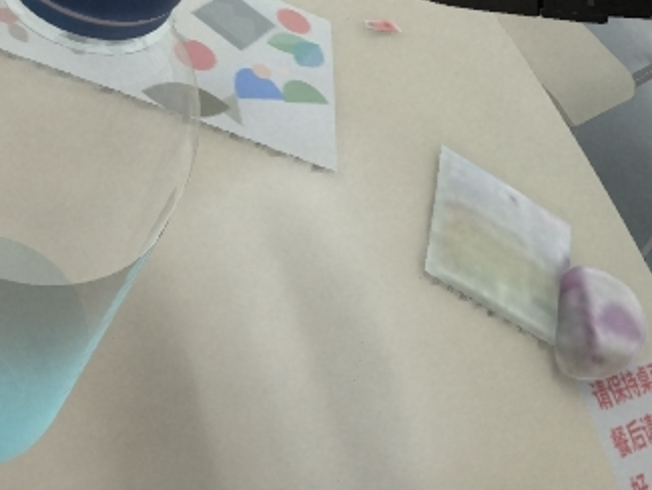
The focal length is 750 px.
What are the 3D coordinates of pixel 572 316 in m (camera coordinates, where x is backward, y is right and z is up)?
(-0.430, 0.146, -0.043)

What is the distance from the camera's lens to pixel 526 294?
435 millimetres

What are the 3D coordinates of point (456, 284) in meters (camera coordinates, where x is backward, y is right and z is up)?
(-0.415, 0.072, -0.022)

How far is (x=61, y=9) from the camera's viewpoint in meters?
0.107

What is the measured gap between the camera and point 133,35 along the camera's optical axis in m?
0.116

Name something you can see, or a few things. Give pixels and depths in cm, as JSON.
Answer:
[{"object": "flat square package", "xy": [470, 241], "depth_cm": 43.4}, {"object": "clear water bottle", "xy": [11, 199], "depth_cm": 11.9}]

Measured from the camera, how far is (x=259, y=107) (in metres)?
0.419

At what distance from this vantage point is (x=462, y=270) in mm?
420

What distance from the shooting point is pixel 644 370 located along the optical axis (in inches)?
18.35

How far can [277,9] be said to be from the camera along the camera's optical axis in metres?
0.486

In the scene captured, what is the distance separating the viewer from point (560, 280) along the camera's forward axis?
463 millimetres
